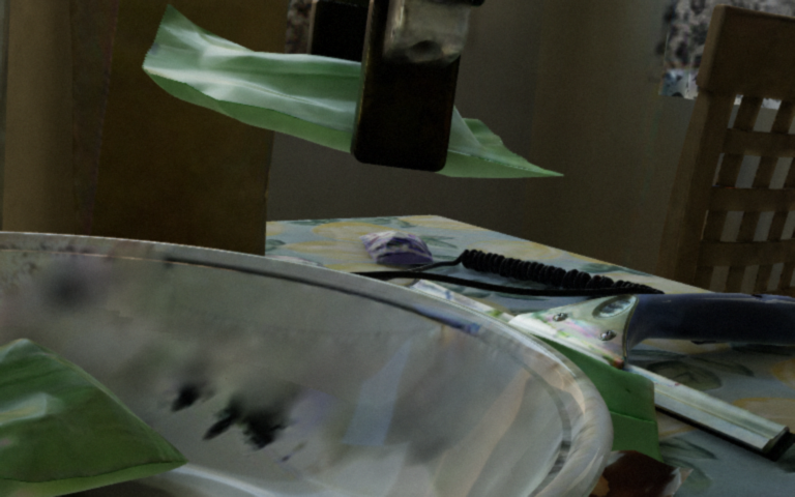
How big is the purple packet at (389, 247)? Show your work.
Real span ≈ 4.4 cm
Opposite edges: (365, 247), (427, 247)
Apparent span = 427 - 365 = 62 px
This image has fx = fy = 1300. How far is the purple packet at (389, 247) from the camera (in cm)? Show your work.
Distance = focal length × real span / apparent span = 1300 × 4.4 / 62 = 92.3 cm
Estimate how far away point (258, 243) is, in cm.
71.0
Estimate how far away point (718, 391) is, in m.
0.628
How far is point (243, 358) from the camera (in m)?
0.479
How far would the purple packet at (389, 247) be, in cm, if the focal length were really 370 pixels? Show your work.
Distance = focal length × real span / apparent span = 370 × 4.4 / 62 = 26.3 cm
